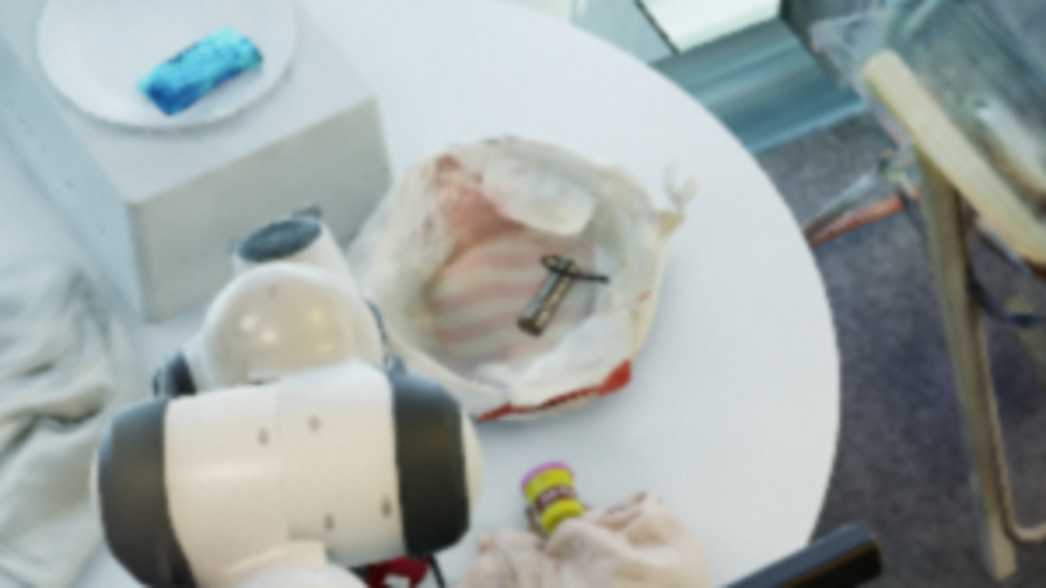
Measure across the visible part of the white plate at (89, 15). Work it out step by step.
True size ≈ 23.6 cm
Edges: (38, 36), (293, 36)
Apparent size = 293 - 38 = 255 px
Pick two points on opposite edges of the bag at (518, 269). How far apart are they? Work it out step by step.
True size ≈ 29.0 cm
Edges: (371, 218), (653, 317)
Apparent size = √((653 - 371)² + (317 - 218)²) = 299 px
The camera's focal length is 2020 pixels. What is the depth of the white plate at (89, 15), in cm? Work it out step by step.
Distance = focal length × true size / apparent size = 2020 × 23.6 / 255 = 186.9 cm
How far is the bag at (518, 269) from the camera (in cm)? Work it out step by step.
Distance = focal length × true size / apparent size = 2020 × 29.0 / 299 = 195.9 cm
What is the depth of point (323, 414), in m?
1.13
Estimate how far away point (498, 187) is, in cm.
196.1
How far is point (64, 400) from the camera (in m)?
1.85
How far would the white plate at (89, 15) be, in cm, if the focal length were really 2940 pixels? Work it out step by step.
Distance = focal length × true size / apparent size = 2940 × 23.6 / 255 = 272.1 cm
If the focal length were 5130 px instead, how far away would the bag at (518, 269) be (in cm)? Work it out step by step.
Distance = focal length × true size / apparent size = 5130 × 29.0 / 299 = 497.6 cm
